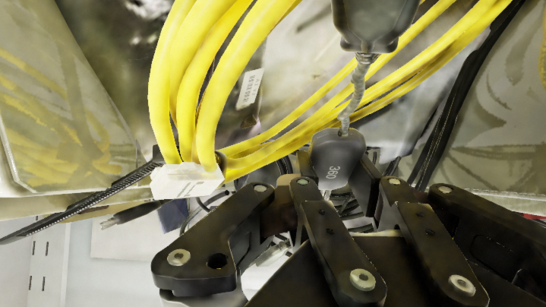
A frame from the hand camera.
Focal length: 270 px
### From point x=250, y=145, how far is the yellow cable @ x=206, y=30? (Unit: cm) Number only.
10.0

### What is the depth value of the yellow cable @ x=206, y=30? (Unit: cm) Number only.
5.4

### which is deeper point x=514, y=96 or point x=197, y=279
point x=514, y=96

### Distance of point x=481, y=97 from the lens? (Unit: cm) Number only.
14.1

### What's the camera depth reading for point x=333, y=42? (Unit: cm) Number only.
15.4

